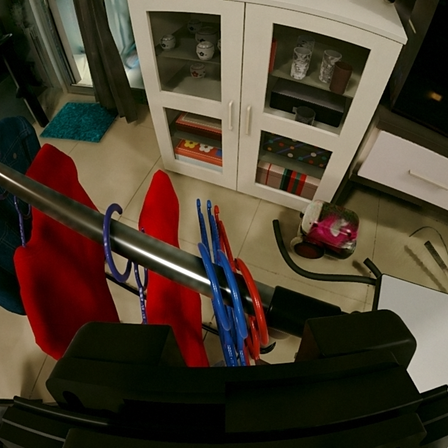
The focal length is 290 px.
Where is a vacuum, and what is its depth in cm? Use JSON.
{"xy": [318, 217], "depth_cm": 105.3}
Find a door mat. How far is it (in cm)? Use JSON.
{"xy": [93, 126], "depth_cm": 158.6}
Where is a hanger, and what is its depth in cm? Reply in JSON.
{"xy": [220, 314], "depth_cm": 17.2}
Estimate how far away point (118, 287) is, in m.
1.132
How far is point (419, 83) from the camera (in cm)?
64.3
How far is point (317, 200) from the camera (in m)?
1.101
